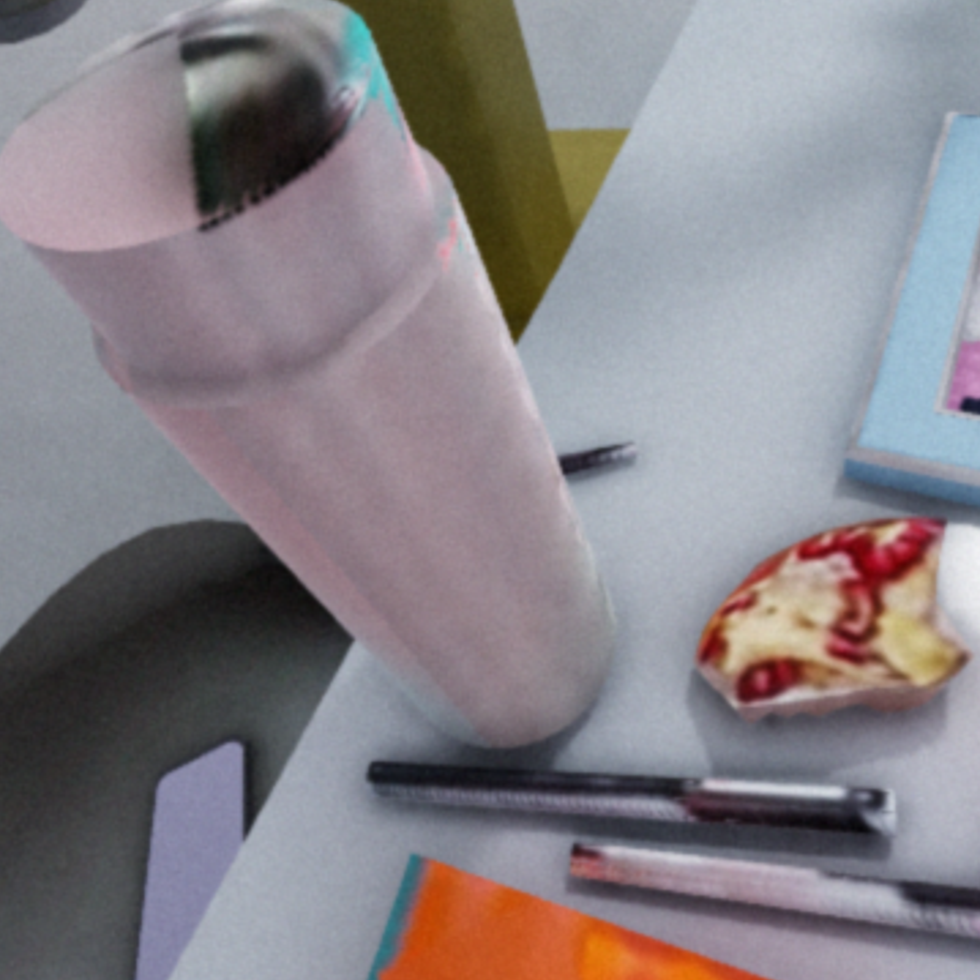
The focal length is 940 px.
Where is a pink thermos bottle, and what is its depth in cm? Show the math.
Location: (358, 435)
Endpoints: (204, 478), (488, 280)
Size in the image = √((488 − 204)² + (478 − 280)²) = 346 px
Physical size ≈ 6.1 cm
Distance from the camera = focal length × physical size ÷ size in the image = 940 × 6.1 ÷ 346 = 16.6 cm
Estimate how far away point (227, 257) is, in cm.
12.6
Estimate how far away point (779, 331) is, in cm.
34.5
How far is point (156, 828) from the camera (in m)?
0.570
